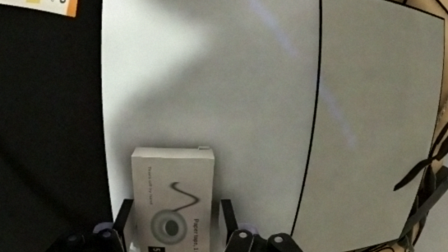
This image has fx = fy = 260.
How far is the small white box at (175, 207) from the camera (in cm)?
16.4
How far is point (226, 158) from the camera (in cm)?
16.6
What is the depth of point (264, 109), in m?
0.16
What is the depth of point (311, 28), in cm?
14.8
